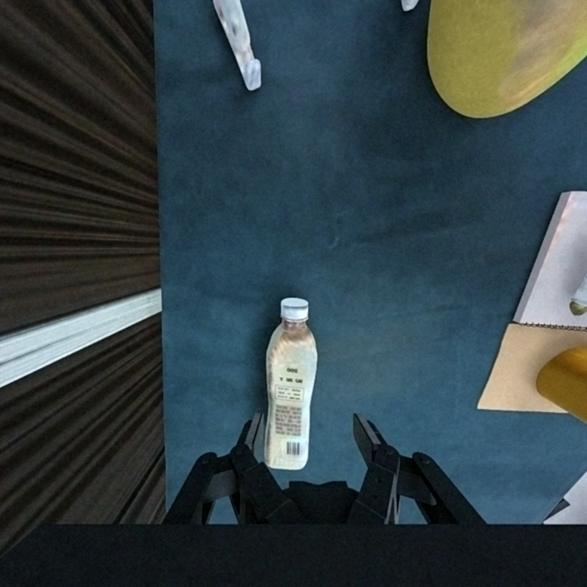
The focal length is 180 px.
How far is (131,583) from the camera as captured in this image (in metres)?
0.017

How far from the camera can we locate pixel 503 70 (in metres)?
0.119

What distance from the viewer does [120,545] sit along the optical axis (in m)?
0.020

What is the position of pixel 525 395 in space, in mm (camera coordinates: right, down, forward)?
(340, 150, 258)

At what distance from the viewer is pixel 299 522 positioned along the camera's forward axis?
69 mm

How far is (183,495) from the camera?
8.6cm

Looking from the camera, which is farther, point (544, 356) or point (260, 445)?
point (544, 356)

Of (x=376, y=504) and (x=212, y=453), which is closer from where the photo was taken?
(x=376, y=504)

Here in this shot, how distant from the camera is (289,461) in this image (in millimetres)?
223

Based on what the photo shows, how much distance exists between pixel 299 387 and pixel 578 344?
37.8 centimetres

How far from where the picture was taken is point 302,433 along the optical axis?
214 mm

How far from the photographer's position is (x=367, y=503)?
7.8 centimetres

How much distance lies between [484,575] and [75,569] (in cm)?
4.2

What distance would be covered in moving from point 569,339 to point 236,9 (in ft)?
1.634

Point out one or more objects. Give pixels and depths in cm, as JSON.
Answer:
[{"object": "beige drink bottle", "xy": [293, 407], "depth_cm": 20.3}]

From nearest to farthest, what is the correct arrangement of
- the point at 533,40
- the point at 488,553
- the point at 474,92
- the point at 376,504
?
1. the point at 488,553
2. the point at 376,504
3. the point at 533,40
4. the point at 474,92

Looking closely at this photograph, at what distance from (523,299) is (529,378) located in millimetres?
129

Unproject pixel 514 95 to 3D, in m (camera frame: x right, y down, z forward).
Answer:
(0.165, -0.147, 0.131)
